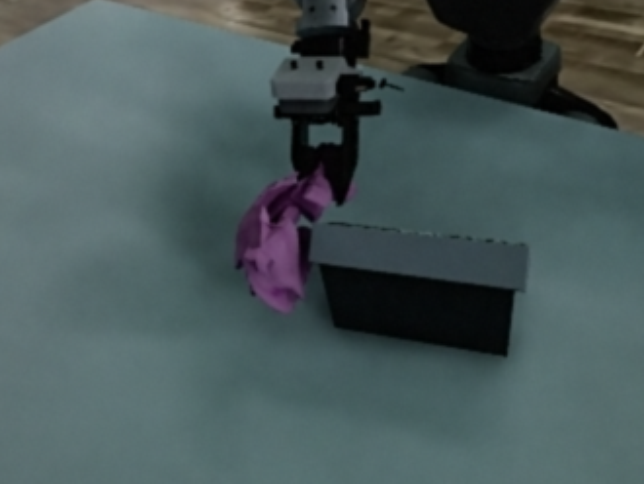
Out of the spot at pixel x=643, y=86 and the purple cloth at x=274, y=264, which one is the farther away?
The spot at pixel x=643, y=86 sits farther back.
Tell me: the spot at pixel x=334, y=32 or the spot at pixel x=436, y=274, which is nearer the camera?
The spot at pixel x=436, y=274 is nearer.
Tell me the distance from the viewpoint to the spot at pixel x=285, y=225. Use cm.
It's about 43 centimeters away.
